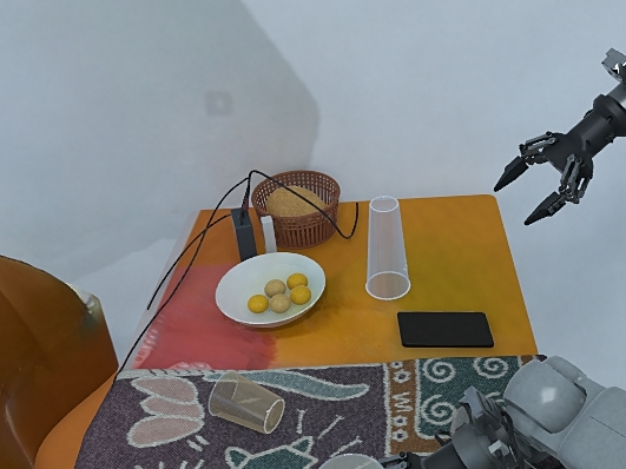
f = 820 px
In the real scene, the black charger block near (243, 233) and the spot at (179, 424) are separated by 0.41 meters, point to point.
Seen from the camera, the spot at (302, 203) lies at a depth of 1.58 meters.
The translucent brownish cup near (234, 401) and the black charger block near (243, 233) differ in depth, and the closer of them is the translucent brownish cup.
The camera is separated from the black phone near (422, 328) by 1.34 meters.
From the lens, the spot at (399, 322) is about 1.36 meters away.
